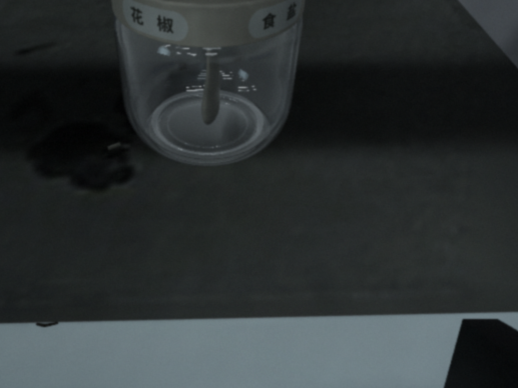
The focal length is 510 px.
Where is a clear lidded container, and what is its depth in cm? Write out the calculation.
Pixel: (206, 100)
Opposite edges: (120, 76), (295, 76)
Span in pixels = 295 − 120 = 175 px
Physical span ≈ 7.4 cm
Depth = focal length × physical span / span in pixels = 510 × 7.4 / 175 = 21.6 cm
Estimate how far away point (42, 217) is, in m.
0.218
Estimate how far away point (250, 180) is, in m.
0.236
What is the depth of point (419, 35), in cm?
33.5
